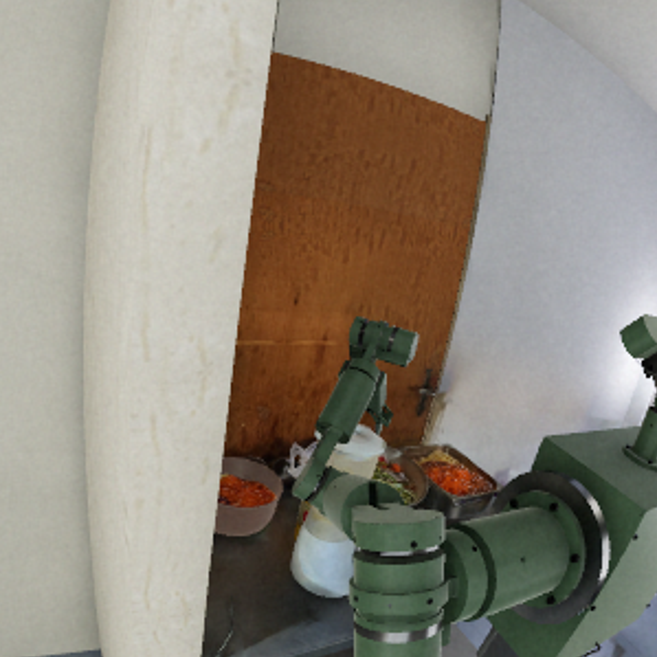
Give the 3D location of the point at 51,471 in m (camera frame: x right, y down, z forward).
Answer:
(-0.822, 0.412, 1.292)

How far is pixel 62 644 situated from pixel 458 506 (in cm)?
158.7

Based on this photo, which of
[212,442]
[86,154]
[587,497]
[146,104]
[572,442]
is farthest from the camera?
[86,154]

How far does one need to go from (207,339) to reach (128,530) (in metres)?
0.315

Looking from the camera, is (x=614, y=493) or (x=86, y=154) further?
(x=86, y=154)

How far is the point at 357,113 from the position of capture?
1.424 meters

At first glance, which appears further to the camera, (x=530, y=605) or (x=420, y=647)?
(x=530, y=605)

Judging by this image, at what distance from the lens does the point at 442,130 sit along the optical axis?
5.222 feet

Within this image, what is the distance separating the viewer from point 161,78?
50.2 cm

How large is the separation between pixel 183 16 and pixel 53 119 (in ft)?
2.538

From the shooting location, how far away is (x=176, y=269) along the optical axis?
0.577 metres

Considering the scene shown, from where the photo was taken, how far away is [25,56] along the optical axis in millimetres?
963

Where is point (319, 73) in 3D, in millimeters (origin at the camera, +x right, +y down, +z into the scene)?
(1, -734, 1330)

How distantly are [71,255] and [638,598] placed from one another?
141.3cm

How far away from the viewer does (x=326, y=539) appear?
109.3 centimetres

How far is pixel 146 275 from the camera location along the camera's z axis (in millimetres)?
560

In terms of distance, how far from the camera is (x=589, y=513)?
1.587 ft

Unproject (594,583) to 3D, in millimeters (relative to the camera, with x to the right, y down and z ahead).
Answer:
(309, 262, 458)

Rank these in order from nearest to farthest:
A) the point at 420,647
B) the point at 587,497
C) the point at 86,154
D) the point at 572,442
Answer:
the point at 420,647 < the point at 587,497 < the point at 572,442 < the point at 86,154

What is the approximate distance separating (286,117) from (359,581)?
122.7cm

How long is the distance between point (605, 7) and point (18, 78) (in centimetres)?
186.3

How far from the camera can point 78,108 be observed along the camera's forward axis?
1075 millimetres

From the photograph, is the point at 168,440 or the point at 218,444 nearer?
the point at 168,440
